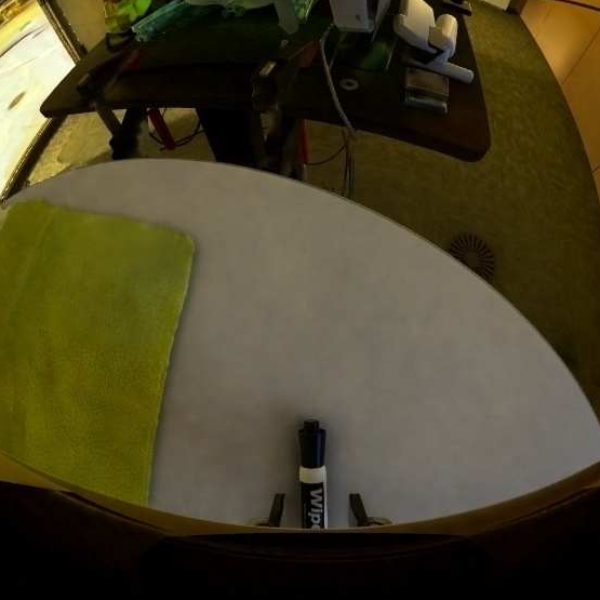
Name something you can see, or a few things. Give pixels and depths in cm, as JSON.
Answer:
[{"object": "cord", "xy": [349, 169], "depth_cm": 33.6}, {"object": "controller", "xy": [431, 54], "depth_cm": 21.2}]

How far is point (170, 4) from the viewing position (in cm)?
26.1

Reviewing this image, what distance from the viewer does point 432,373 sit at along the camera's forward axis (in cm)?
19.7

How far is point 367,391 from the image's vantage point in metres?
0.197

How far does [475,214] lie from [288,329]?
1.101m

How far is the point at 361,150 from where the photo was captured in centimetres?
108.6

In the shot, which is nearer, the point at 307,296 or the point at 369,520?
the point at 369,520

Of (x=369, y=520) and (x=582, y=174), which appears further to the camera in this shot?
(x=582, y=174)

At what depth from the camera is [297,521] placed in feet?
0.579

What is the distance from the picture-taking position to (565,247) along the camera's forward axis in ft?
3.142

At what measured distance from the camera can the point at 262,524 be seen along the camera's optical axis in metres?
0.120

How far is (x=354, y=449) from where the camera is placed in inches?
7.40

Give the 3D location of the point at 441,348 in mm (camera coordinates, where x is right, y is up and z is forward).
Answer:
(101, -35, 201)

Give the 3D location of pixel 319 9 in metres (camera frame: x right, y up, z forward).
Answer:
(0.022, 0.414, 0.293)

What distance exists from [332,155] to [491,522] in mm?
1222

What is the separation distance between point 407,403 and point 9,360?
37.3 cm

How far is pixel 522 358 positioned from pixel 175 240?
29.3 centimetres

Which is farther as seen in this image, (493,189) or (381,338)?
(493,189)
